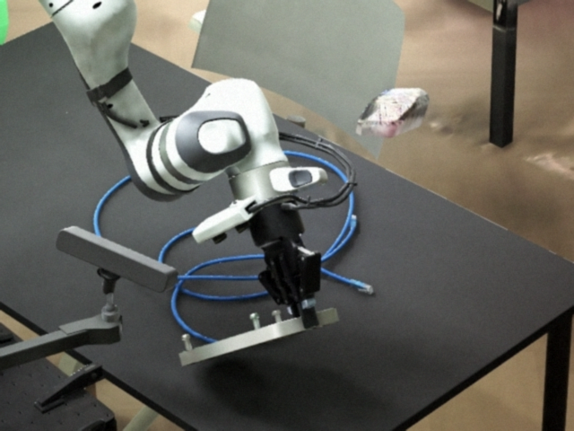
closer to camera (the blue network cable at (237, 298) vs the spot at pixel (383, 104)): the blue network cable at (237, 298)
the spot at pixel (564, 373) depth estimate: 11.0 ft
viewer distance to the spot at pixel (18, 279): 10.7 ft
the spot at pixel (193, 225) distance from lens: 11.1 ft
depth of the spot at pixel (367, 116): 12.4 ft
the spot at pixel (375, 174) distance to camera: 11.5 ft
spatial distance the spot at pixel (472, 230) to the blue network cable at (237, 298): 1.4 ft
